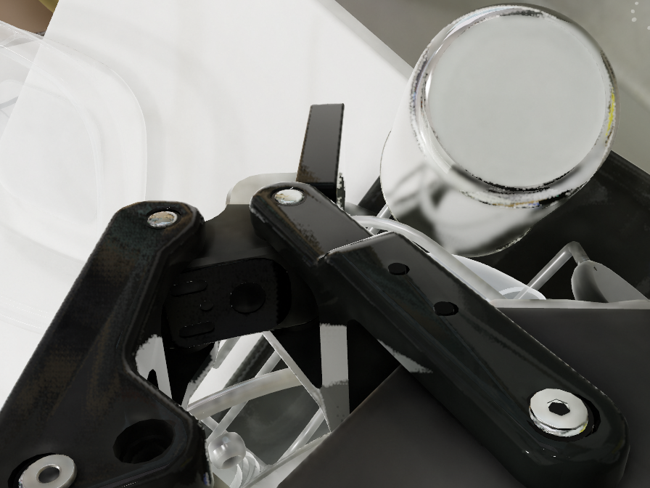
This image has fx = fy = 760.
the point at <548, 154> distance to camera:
193 mm
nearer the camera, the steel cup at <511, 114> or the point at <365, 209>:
the steel cup at <511, 114>
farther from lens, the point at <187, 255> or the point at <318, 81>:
the point at <318, 81>
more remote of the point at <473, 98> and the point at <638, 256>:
the point at <638, 256>
